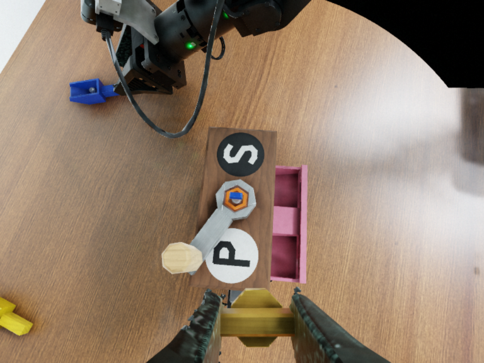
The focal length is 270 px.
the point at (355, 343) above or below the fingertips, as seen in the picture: below
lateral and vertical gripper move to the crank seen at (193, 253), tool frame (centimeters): left by 3.4 and down by 1.4
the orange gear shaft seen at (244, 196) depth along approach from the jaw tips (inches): 4.1
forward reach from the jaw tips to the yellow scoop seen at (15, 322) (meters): 0.178
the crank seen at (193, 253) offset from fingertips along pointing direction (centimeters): 5.7
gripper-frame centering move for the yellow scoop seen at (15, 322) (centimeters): left by 27.6 and down by 18.7
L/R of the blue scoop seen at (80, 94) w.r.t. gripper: left
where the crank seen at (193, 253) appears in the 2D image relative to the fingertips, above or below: above
